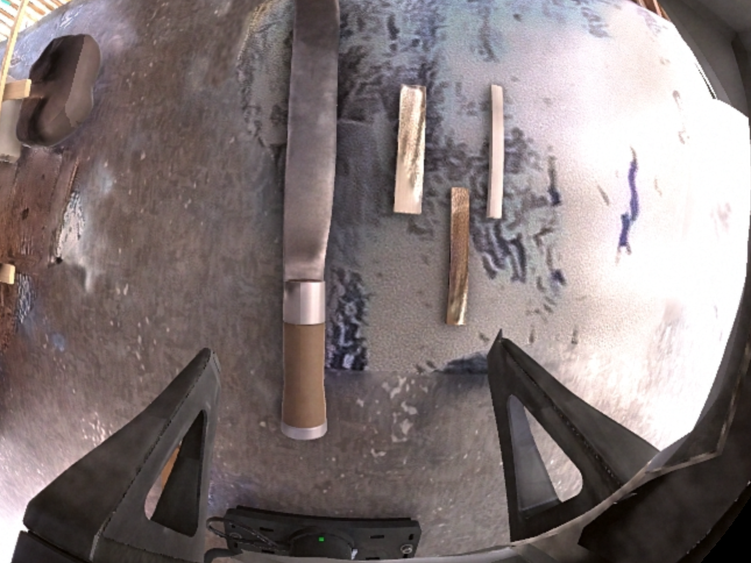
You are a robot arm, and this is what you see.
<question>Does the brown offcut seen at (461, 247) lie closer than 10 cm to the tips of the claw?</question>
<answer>No</answer>
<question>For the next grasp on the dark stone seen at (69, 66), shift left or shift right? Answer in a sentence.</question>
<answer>For alignment with the dark stone seen at (69, 66), the direction of travel is left.</answer>
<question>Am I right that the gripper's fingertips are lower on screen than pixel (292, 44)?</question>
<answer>Yes.</answer>
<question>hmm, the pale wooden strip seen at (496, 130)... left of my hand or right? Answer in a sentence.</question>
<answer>To center on the pale wooden strip seen at (496, 130), the arm must translate right.</answer>
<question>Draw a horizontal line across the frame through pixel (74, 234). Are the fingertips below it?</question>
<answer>Yes.</answer>
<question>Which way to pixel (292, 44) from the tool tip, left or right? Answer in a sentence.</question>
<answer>With the gripper as reference, pixel (292, 44) sits to the left.</answer>
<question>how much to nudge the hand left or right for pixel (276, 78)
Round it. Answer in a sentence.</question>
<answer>The lateral move that lines the hand up with pixel (276, 78) is 6 cm to the left.</answer>
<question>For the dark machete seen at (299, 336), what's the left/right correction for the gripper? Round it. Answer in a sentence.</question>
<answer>In the left-right direction, the dark machete seen at (299, 336) is displaced from the claw by 3 cm to the left.</answer>
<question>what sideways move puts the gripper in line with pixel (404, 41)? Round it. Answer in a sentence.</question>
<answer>The left/right displacement of pixel (404, 41) relative to the tool tip is 6 cm to the right.</answer>
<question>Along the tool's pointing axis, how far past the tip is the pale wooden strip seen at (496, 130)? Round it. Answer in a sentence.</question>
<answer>Moving straight along its axis, the tool tip reaches the level of the pale wooden strip seen at (496, 130) after 21 cm.</answer>
